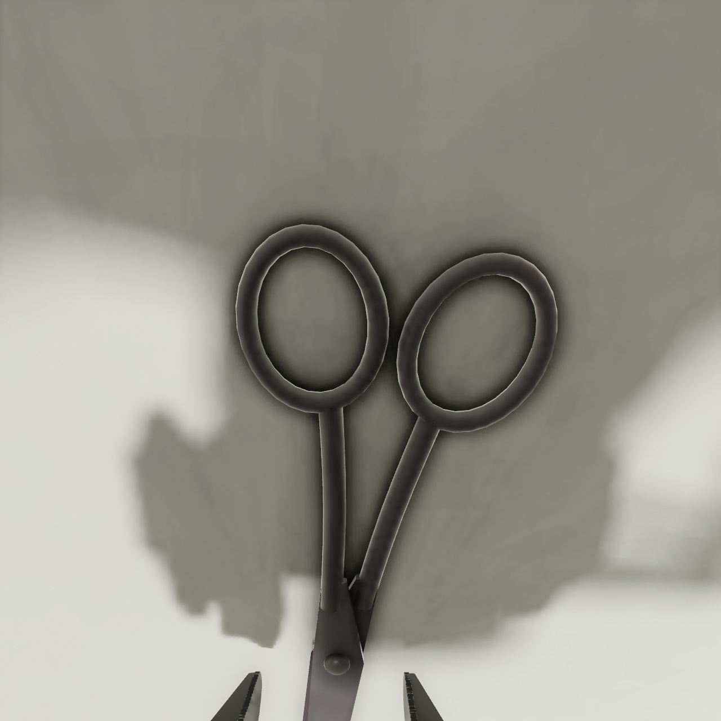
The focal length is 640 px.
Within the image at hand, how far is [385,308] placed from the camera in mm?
109

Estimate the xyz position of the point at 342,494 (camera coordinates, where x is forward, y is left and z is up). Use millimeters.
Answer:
(123, 4, -26)

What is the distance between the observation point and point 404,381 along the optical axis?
0.113m

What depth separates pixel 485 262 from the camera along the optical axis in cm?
10.4

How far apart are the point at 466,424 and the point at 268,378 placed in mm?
37

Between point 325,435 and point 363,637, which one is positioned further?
point 363,637

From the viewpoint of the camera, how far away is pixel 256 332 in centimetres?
11.1

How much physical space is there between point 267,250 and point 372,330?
0.022 meters

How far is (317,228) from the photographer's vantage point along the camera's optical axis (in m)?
0.104

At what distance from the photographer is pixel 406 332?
110 mm

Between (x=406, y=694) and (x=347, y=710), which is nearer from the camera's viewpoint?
(x=406, y=694)

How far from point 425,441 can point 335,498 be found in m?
0.021

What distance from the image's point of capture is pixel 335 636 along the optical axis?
13.8 cm

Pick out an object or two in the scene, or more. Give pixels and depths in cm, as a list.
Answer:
- metal scissors (347,646): 13.9 cm

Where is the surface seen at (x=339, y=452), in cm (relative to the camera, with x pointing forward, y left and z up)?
(11.9, 0.4, -1.7)

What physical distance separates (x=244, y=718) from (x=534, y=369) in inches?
3.22

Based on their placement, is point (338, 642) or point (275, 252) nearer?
point (275, 252)

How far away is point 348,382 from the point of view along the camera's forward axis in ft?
0.377
